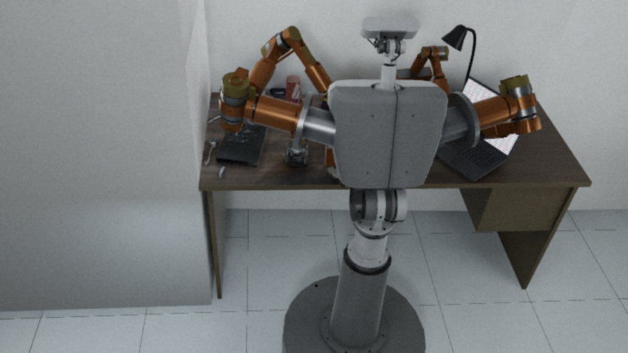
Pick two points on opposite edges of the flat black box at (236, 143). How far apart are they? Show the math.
Actual size ≈ 16.2 cm
Endpoints: (221, 142), (262, 147)
Apparent size = sqrt((262 - 221)^2 + (147 - 142)^2) = 41 px
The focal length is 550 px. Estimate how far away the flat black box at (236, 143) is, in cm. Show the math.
Distance = focal length * actual size / apparent size = 550 * 16.2 / 41 = 217.3 cm
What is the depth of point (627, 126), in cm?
275.0
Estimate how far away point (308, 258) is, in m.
2.762
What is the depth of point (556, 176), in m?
2.191
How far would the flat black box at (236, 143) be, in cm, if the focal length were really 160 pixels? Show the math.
Distance = focal length * actual size / apparent size = 160 * 16.2 / 41 = 63.2 cm
